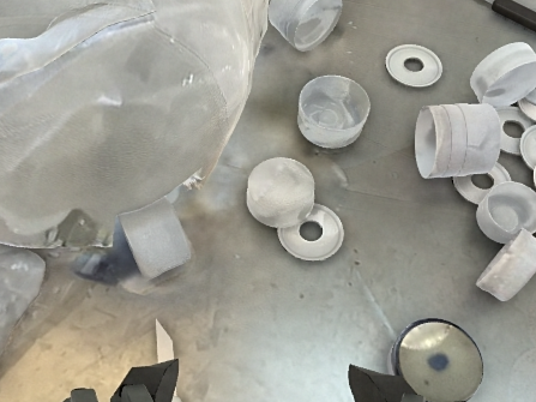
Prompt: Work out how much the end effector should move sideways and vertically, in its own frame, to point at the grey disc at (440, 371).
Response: right: 4.9 inches, down: 1.8 inches

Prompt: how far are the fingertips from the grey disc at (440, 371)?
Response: 7.4 inches

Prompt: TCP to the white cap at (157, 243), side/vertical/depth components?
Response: left: 2.7 inches, up: 1.5 inches, forward: 6.3 inches

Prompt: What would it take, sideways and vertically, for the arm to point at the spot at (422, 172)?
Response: right: 5.7 inches, up: 3.6 inches

